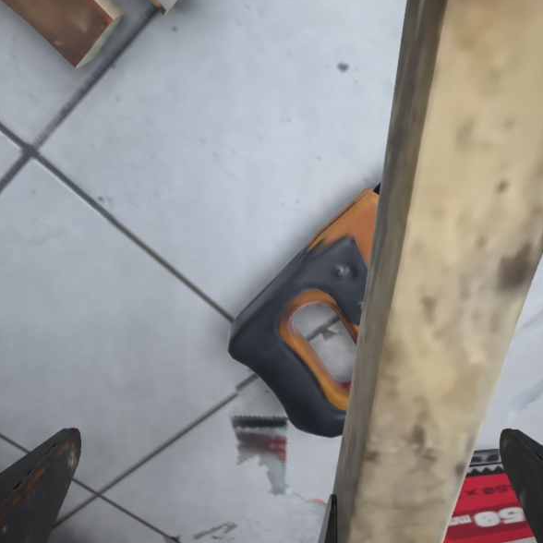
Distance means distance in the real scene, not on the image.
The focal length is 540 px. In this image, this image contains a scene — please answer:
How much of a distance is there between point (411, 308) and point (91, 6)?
20.6 centimetres

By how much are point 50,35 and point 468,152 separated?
21.7 cm

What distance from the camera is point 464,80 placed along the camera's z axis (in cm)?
9.1

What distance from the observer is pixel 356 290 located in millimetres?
309

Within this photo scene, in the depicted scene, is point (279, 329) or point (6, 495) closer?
point (6, 495)

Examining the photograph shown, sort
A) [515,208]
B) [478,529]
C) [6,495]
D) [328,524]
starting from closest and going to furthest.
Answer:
[6,495], [515,208], [328,524], [478,529]

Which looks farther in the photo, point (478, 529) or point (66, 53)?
point (478, 529)

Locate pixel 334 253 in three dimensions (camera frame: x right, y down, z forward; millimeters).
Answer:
(35, -10, 297)

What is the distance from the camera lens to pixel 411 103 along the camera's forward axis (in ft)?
0.335

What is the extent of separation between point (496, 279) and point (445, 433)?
0.156 ft

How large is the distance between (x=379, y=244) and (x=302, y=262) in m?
0.178

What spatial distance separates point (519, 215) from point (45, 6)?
22.5cm

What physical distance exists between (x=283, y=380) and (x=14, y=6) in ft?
0.798

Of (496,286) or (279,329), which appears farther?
(279,329)

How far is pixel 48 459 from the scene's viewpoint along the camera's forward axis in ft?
0.304

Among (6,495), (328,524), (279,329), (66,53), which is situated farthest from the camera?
(279,329)

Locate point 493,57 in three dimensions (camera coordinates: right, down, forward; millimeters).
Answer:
(37, -35, 89)

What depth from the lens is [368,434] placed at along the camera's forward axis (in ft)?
0.459

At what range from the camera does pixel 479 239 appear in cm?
10.8

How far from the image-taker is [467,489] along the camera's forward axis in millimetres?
427

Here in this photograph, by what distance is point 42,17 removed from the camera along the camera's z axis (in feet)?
0.791

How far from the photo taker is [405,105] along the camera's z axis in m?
0.106

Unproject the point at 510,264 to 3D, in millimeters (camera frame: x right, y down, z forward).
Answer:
(49, -1, 112)
